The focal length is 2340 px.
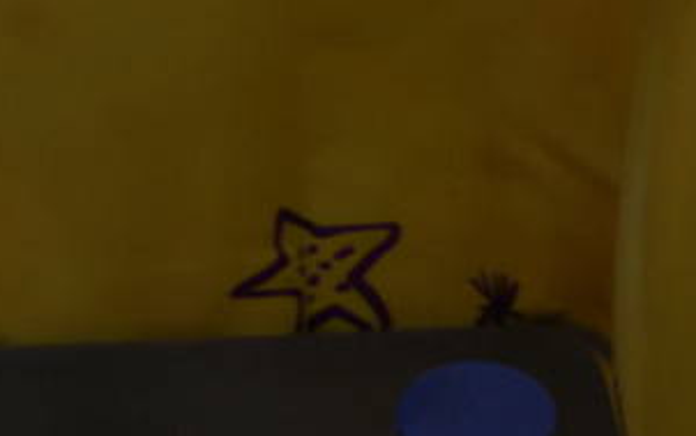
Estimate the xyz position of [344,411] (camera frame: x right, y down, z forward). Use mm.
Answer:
(-2, 107, 1295)

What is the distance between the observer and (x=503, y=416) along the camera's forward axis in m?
0.99

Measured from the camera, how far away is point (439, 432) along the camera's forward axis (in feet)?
3.23

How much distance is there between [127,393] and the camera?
1.31 meters

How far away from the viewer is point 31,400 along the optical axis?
1.30 m

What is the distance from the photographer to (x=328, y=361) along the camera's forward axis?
4.359 feet

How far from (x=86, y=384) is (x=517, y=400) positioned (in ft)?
1.26

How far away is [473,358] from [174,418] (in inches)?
6.85

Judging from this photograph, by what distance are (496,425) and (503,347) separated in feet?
1.16

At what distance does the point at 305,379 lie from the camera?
1316mm

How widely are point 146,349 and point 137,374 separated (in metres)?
0.02

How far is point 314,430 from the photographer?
4.211 feet

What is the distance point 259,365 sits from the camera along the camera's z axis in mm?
1326

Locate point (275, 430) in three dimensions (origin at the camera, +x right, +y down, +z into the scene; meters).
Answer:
(-0.040, 0.116, 1.284)

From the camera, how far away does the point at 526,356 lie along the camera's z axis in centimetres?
133.2

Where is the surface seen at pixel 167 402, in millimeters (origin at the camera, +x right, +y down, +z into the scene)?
(-100, 102, 1301)

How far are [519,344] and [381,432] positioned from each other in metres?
0.11
